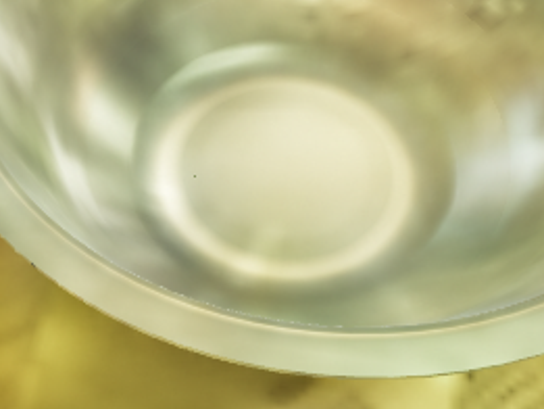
the spot at pixel x=126, y=303/the spot at pixel x=338, y=293 closer to camera = spot at pixel x=126, y=303
d(the spot at pixel x=388, y=188, the spot at pixel x=265, y=170) (cm) = 2.8
estimated depth of the spot at pixel x=121, y=53 (cm) = 17.3
